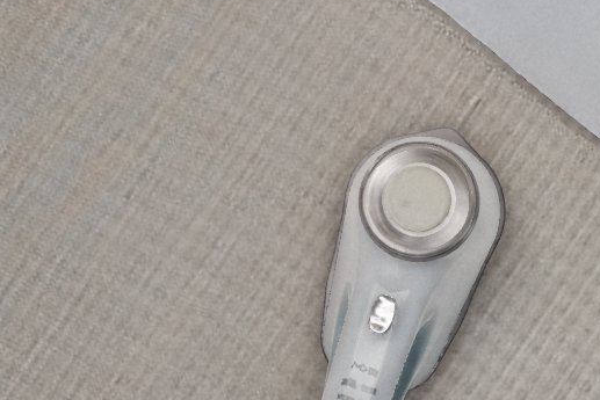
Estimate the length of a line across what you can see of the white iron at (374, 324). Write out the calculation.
Real size ≈ 6.5 cm
Edge pixels: (322, 313), (452, 341)
Size in the image = √((452 − 322)² + (341 − 313)²) = 133 px
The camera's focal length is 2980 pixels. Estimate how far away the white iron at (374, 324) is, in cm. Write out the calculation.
Distance = focal length × real size / size in the image = 2980 × 6.5 / 133 = 145.6 cm
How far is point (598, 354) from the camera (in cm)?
146.7
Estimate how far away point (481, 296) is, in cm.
147.1
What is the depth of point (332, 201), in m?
1.475
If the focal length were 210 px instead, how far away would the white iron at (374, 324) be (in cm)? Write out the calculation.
Distance = focal length × real size / size in the image = 210 × 6.5 / 133 = 10.3 cm
